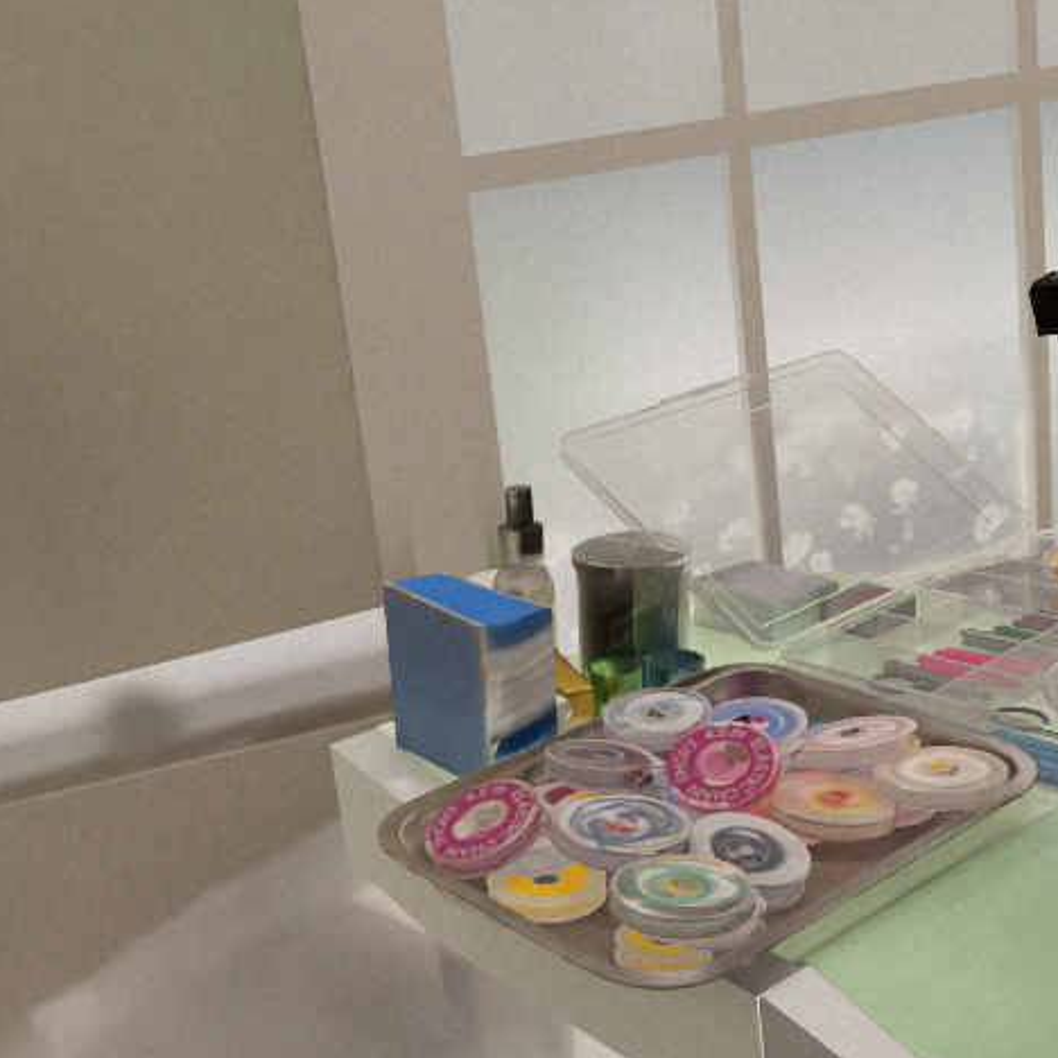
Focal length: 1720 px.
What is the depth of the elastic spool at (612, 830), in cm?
75.1
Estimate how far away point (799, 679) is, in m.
0.919
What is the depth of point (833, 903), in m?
0.711
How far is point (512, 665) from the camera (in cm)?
87.0
